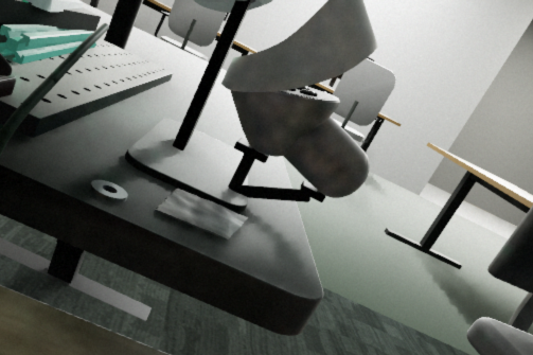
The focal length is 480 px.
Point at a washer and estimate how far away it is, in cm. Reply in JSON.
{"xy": [117, 197], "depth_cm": 22.8}
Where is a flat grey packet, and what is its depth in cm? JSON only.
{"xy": [214, 212], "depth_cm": 26.8}
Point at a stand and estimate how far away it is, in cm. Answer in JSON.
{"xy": [228, 187], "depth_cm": 31.5}
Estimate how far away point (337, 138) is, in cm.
28.1
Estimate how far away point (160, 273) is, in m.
0.222
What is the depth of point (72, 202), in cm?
21.4
